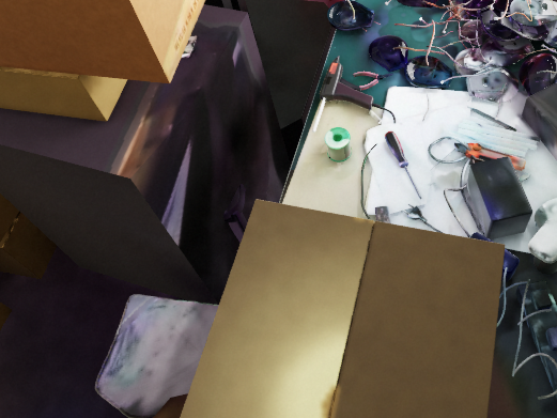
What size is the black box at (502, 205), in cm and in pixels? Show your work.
True size ~ 15.7 cm
Edges: (485, 160), (513, 235)
Apparent size = sqrt((513 - 485)**2 + (235 - 160)**2) = 80 px
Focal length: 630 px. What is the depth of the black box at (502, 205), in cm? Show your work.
Depth = focal length * true size / apparent size = 630 * 15.7 / 80 = 123.6 cm
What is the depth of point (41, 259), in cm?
214.4
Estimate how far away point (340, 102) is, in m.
1.503
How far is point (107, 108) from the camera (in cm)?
141.3
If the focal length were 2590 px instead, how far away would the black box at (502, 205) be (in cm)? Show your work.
Depth = focal length * true size / apparent size = 2590 * 15.7 / 80 = 508.3 cm
